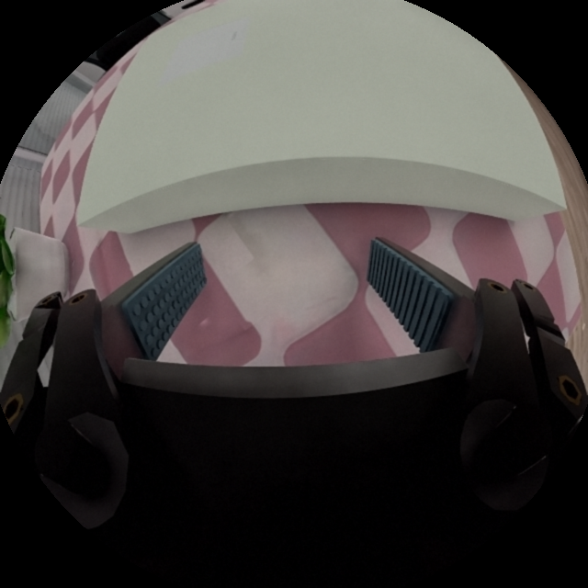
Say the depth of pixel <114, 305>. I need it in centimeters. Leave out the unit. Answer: 4.2
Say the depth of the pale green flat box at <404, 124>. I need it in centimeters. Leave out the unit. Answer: 6.1
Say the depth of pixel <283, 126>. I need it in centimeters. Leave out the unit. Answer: 6.8
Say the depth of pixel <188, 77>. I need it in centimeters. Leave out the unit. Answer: 6.9
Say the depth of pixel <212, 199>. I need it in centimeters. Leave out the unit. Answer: 10.5
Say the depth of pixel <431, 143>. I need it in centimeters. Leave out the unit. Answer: 6.0
